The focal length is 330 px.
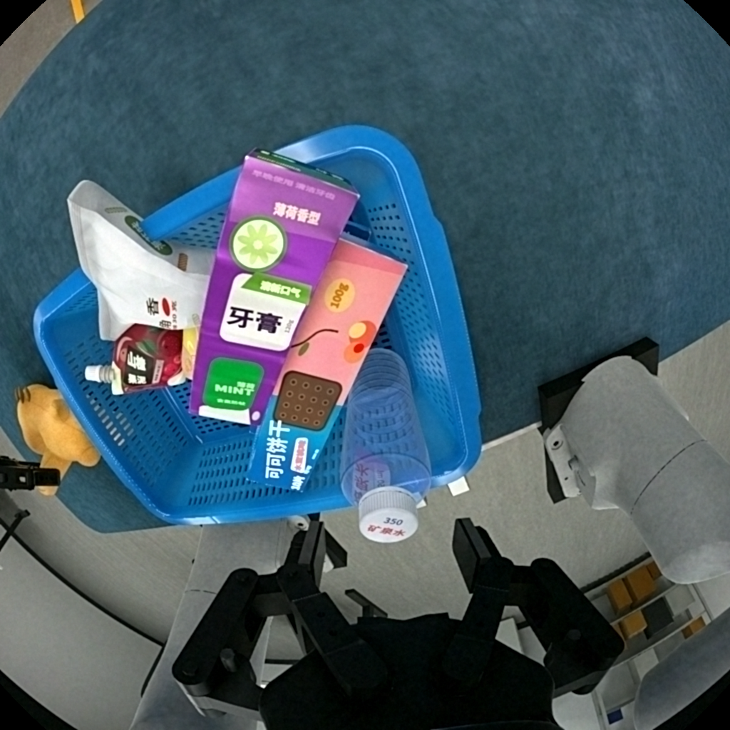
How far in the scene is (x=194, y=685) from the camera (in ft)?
0.170

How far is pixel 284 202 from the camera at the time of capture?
0.135 metres

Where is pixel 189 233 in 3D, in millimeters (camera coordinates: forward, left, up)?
(192, 118, 89)

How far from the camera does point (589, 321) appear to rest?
30.5 cm

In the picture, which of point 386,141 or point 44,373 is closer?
point 386,141

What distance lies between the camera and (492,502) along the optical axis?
1.510m

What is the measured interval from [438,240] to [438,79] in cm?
17.8

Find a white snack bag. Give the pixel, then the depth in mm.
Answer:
(138, 261), 162 mm

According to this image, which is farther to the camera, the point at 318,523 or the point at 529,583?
the point at 318,523

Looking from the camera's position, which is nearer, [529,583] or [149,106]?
[529,583]

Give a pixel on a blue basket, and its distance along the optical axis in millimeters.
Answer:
(62,324), 217 millimeters

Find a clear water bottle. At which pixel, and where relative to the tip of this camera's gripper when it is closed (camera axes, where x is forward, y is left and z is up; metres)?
[383,453], offset (0.027, 0.002, 0.038)

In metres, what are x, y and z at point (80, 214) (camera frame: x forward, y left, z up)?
(0.132, 0.167, 0.088)

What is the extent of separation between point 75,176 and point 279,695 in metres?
0.450

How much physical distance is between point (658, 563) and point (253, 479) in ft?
1.196

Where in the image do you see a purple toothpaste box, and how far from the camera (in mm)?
[279,230], 144 mm

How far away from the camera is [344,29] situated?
0.184 m

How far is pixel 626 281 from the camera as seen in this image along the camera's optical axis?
283 mm

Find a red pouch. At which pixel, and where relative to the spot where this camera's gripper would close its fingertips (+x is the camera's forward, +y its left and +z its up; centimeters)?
(152, 349), offset (7.3, 18.2, 10.0)

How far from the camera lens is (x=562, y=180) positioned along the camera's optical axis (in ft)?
0.795

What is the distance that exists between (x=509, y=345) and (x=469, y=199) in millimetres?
150

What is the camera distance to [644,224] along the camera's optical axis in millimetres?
252
